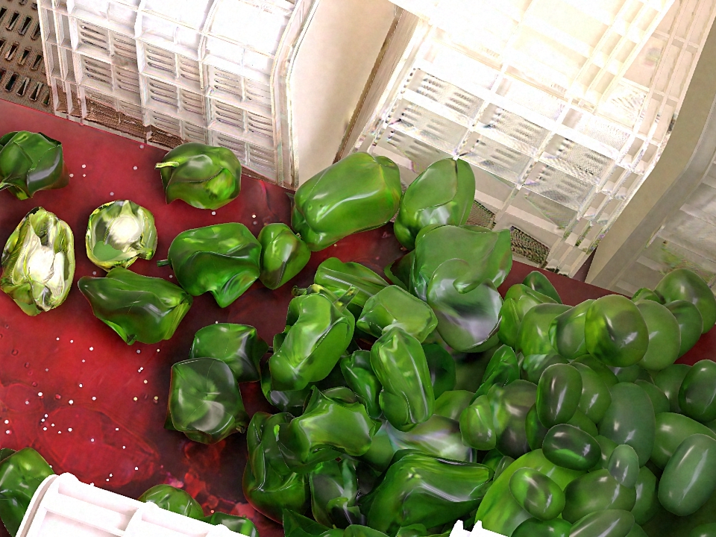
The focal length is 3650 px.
### What's the distance to the cut green pepper @ (44, 256) from the camera position? Measure in feet.
Approximately 12.8 feet.

### Less than 7 feet from the camera: is that where the wide green pepper @ (210, 267) is?
No.

### Pixel (68, 165) — depth? Measure in feet.
Approximately 13.1 feet.

### Quick check: how far is pixel (529, 231) from the cut green pepper @ (44, 256)? Measure in feet.
Approximately 1.8 feet.

### Find the distance between pixel (289, 100) and the camera. Measure in feet.
Approximately 12.6 feet.

